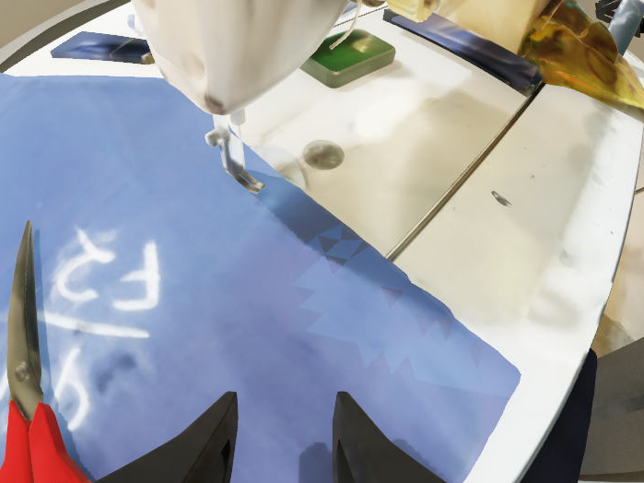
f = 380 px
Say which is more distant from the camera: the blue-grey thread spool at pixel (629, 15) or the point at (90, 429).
the blue-grey thread spool at pixel (629, 15)
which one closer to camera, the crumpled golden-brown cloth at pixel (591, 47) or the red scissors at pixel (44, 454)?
the red scissors
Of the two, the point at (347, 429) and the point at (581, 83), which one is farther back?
the point at (581, 83)
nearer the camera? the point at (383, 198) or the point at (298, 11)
the point at (298, 11)
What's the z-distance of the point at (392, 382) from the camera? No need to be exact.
16 cm
